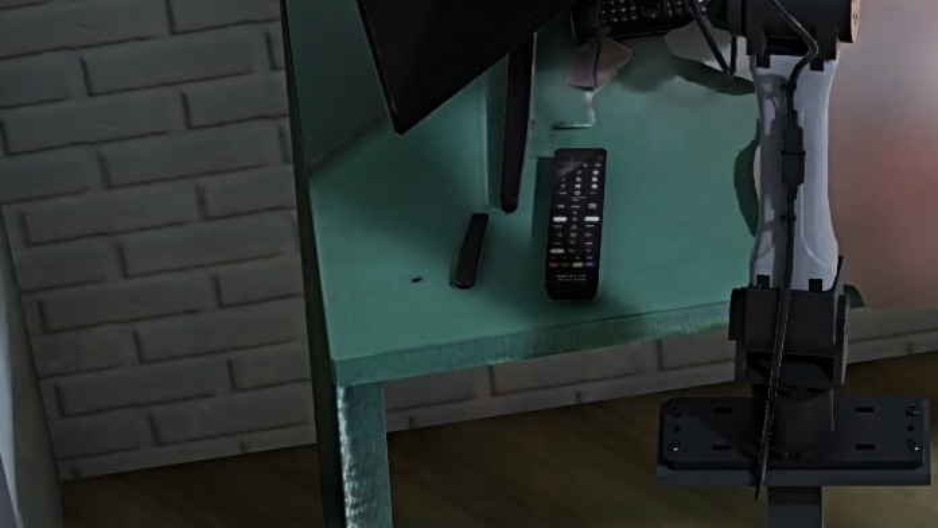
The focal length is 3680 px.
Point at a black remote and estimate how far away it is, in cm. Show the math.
Pixel: (575, 190)
Endpoints: (547, 222), (602, 226)
Span in the image = sqrt((602 - 547)^2 + (226 - 222)^2) = 55 px
Physical span ≈ 4.6 cm
Distance from the camera = focal length * physical span / span in the image = 3680 * 4.6 / 55 = 307.8 cm
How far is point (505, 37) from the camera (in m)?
3.09
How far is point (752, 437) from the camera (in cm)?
283.5
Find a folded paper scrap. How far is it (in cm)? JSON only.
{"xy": [599, 66], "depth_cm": 324.4}
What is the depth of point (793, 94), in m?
2.69
